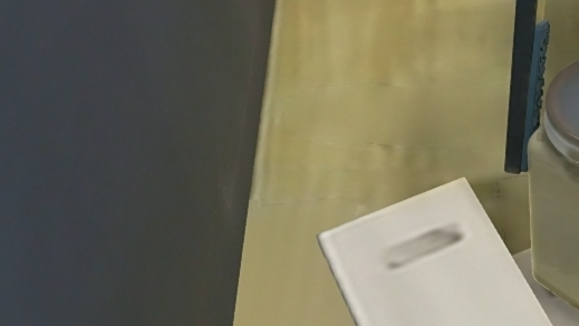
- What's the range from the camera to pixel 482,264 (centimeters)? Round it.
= 39
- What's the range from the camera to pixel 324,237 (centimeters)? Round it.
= 41
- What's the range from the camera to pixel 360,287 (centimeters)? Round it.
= 39
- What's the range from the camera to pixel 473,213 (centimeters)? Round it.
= 40
